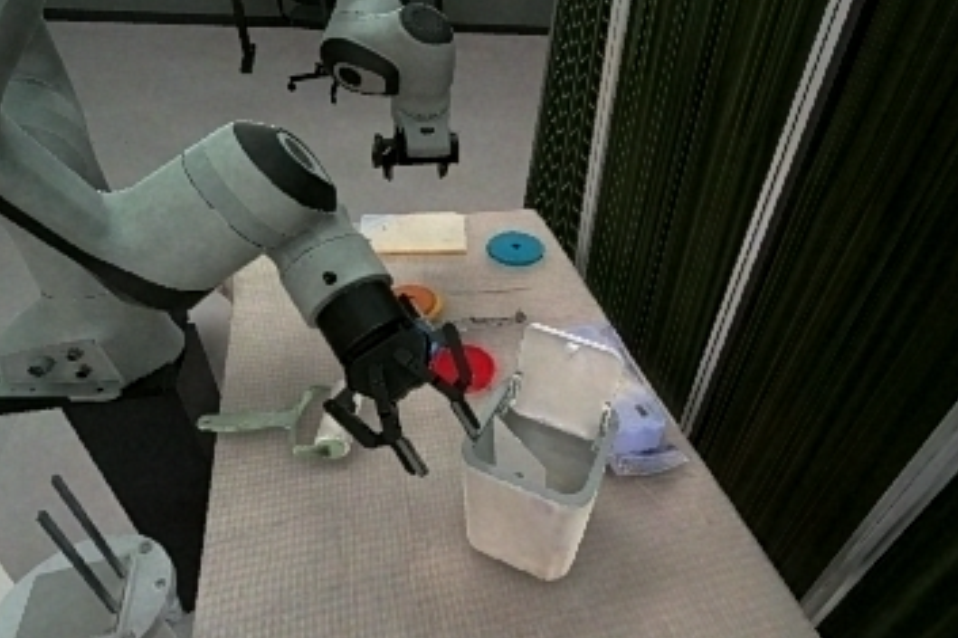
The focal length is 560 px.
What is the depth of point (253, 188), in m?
0.42
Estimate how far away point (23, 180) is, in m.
0.34
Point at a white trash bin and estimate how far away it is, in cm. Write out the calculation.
Pixel: (579, 441)
Edge pixels: (499, 558), (573, 336)
Size in pixels = sqrt((573 - 499)^2 + (558 - 336)^2) = 234 px
Real size: about 26.2 cm
Distance = focal length * real size / size in pixels = 560 * 26.2 / 234 = 62.7 cm
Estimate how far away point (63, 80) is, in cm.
63.7
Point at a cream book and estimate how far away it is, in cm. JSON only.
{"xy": [413, 242], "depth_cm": 113.3}
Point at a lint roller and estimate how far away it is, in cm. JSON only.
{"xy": [335, 441], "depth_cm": 70.2}
